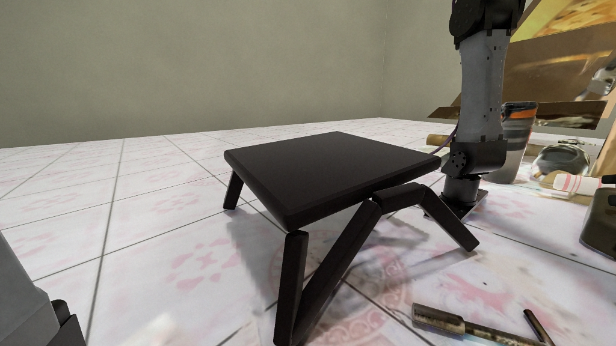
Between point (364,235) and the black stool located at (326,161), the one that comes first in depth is point (364,235).
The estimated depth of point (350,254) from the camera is 23cm.
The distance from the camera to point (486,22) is 35cm.
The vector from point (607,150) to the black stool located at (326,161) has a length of 76cm.
